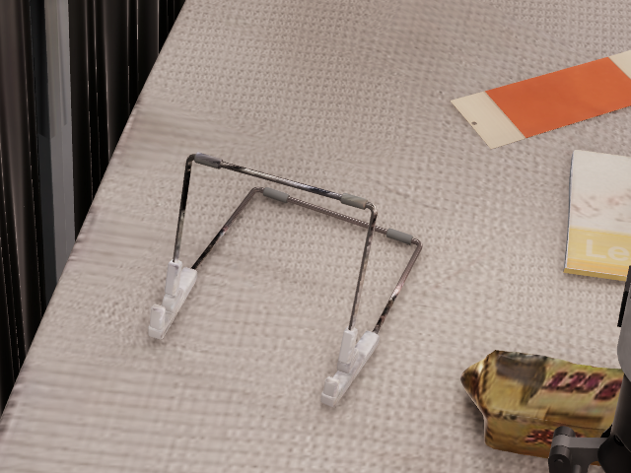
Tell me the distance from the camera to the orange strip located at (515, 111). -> 156 centimeters.
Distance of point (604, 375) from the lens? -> 128 centimeters.
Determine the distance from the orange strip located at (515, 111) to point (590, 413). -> 38 centimeters.
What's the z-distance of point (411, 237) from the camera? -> 142 centimeters.
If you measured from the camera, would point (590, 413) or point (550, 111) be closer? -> Point (590, 413).
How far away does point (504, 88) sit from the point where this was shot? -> 158 centimeters.
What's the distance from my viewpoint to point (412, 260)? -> 140 centimeters.
